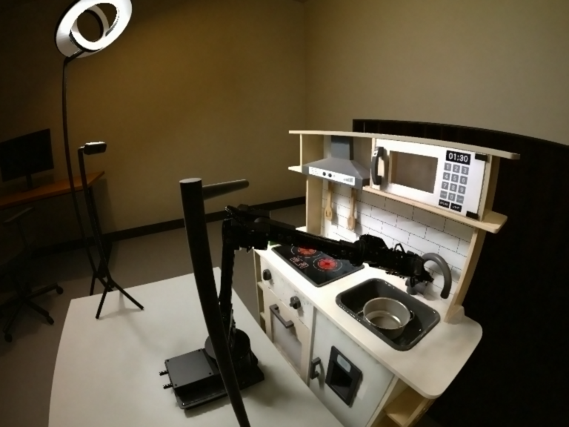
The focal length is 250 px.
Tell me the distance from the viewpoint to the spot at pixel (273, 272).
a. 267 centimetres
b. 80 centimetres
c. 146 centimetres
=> b.
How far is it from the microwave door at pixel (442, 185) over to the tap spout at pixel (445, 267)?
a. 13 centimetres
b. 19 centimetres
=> b.
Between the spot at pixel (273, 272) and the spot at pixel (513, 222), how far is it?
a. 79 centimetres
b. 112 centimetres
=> b.
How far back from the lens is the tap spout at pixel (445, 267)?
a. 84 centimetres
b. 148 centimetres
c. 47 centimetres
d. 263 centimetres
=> c.
